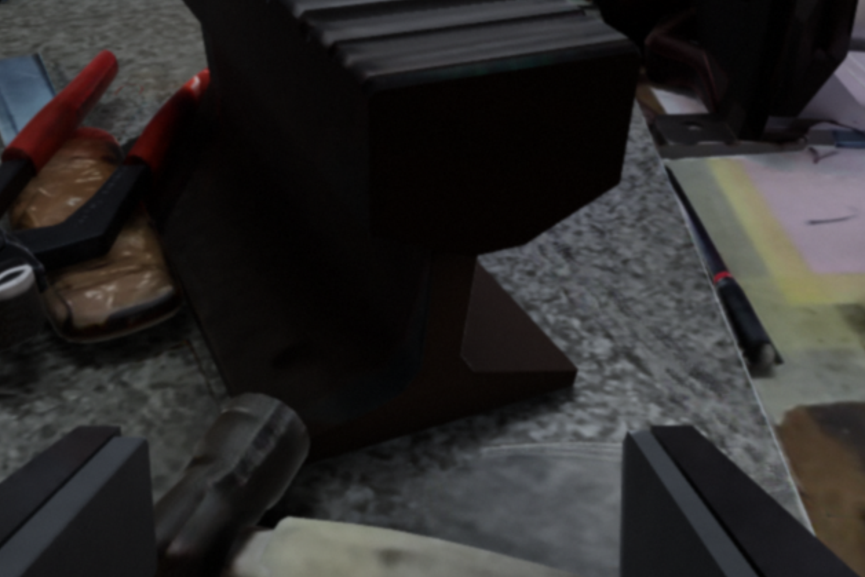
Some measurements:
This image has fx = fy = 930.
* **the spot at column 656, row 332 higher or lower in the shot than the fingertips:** higher
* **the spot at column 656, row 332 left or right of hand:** right
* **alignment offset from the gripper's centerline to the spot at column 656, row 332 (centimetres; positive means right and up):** [7.7, -2.7]
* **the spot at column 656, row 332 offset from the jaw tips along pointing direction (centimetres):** 20.4
